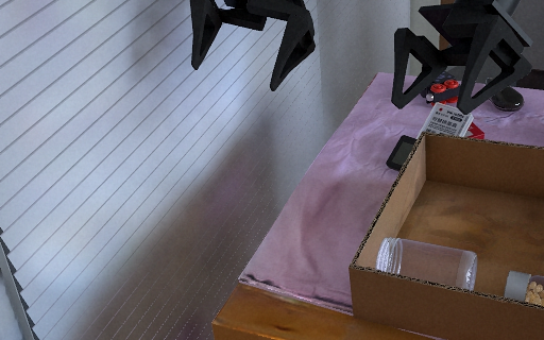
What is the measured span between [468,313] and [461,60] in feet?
0.855

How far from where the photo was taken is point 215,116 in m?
1.163

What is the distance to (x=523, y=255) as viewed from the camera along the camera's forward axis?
83.7 centimetres

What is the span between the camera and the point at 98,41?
2.876 feet

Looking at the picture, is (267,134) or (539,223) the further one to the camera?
(267,134)

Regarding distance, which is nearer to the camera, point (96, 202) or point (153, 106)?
point (96, 202)

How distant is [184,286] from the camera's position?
3.794 feet

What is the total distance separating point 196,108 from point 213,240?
0.730 ft

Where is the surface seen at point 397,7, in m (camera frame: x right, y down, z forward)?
(0.325, -0.418, 2.087)

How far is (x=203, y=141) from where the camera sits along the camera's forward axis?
1142 mm

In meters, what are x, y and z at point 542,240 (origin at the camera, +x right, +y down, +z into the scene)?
(0.285, 0.075, 0.854)

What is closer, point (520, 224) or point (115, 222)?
point (520, 224)

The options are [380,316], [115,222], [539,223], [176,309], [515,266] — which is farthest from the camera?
[176,309]

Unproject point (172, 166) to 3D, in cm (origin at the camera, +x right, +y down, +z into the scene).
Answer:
(-13.1, -0.5, 107.1)

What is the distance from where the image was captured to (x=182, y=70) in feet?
3.461

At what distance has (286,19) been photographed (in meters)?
0.870

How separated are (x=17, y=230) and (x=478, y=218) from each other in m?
0.489

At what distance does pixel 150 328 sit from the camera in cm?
108.3

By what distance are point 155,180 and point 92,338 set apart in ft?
0.694

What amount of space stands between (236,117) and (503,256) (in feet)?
1.699

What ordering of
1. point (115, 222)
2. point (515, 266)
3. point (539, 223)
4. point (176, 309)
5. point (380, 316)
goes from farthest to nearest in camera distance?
point (176, 309) > point (115, 222) > point (539, 223) > point (515, 266) > point (380, 316)

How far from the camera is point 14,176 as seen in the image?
2.575ft

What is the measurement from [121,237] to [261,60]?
43.0 centimetres
